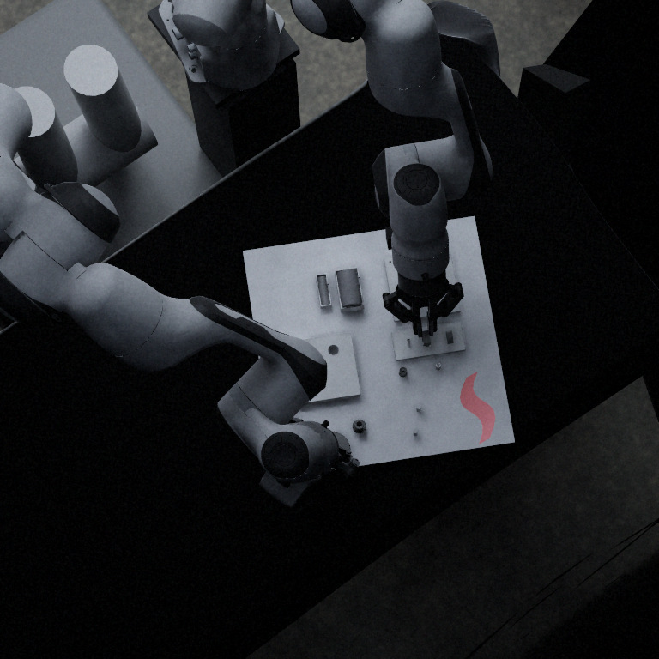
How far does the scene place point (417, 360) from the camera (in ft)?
12.282

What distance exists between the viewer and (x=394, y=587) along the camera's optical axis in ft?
14.437

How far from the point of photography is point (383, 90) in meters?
3.351

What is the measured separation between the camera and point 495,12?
15.466ft

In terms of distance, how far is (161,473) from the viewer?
370.6 cm

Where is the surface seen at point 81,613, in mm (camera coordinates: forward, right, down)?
(3648, -389, 447)

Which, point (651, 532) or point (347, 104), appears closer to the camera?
point (347, 104)

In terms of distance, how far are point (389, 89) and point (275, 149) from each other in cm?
53.7

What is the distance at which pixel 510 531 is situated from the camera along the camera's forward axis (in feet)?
14.513

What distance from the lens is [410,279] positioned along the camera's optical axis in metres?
3.580

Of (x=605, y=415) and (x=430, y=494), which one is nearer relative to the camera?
(x=430, y=494)

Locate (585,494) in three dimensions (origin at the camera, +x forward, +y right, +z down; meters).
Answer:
(4.439, 0.490, 0.316)

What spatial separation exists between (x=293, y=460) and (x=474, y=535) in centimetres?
114.9

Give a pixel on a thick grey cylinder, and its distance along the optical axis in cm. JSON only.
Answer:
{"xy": [350, 293], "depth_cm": 374.1}

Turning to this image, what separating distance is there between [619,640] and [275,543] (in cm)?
96.6

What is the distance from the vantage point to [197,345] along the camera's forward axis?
3284 mm

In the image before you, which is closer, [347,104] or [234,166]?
[347,104]

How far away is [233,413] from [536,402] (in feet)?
1.910
